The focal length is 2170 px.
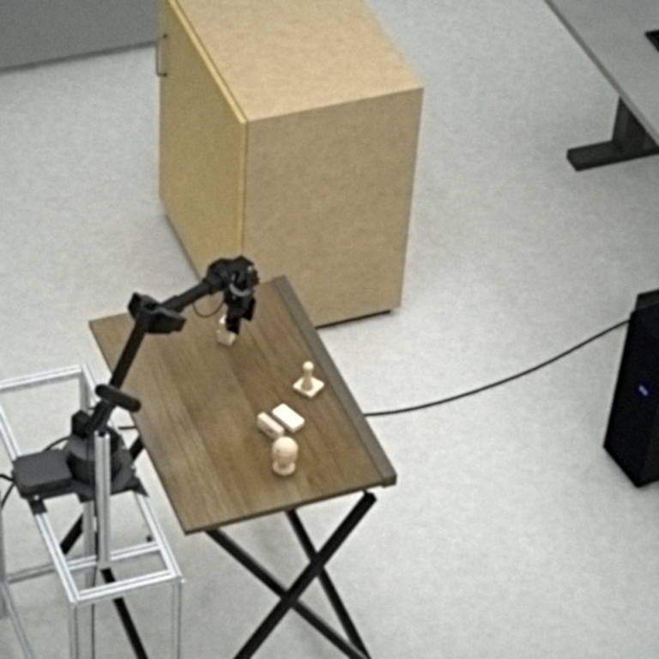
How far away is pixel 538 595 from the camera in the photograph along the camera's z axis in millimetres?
4987

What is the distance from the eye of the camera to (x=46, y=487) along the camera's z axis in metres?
4.138

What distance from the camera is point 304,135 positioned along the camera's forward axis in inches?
201.57

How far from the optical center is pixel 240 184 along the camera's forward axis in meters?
5.149

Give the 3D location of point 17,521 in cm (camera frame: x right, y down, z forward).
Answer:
(-72.8, 44.8, 506.4)

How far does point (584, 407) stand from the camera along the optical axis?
545.2cm

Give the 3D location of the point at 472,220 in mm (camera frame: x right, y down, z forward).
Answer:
(393, -298, 5965)

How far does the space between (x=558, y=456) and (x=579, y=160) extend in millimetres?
1143

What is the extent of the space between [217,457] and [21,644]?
2.390 ft

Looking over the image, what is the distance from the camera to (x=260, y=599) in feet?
16.184

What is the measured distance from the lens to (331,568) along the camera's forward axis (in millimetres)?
5013

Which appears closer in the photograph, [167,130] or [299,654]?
[299,654]

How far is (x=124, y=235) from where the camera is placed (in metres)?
5.837

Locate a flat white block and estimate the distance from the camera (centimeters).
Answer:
[285,414], 433.3 centimeters

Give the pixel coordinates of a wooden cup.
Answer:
(282,462)

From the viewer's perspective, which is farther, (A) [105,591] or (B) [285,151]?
(B) [285,151]

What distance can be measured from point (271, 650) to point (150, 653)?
0.268m

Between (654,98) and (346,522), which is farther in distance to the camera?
(654,98)

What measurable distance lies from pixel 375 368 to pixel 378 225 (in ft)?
1.223
